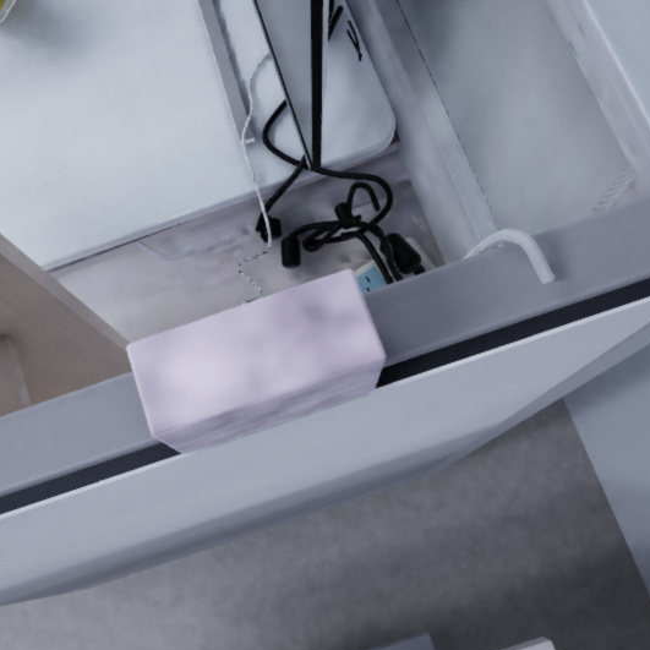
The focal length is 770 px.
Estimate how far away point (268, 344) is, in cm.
28.7
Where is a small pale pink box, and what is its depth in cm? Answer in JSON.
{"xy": [290, 333], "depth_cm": 28.7}
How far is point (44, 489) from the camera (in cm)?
35.7
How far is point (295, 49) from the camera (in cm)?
58.2
